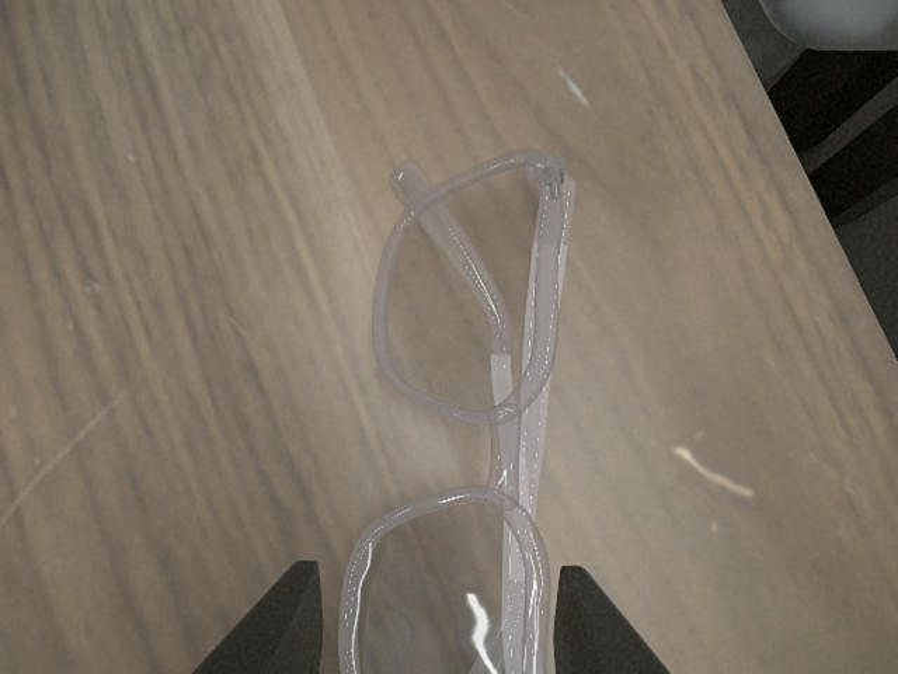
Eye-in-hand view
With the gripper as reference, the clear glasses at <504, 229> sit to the right.
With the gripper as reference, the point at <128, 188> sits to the left.
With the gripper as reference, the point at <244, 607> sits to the left.
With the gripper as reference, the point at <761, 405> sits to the right.
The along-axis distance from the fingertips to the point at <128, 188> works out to 10.8cm.
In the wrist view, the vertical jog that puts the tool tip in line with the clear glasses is 2.6cm up.
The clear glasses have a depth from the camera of 16.4cm.
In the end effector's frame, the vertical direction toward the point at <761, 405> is down.
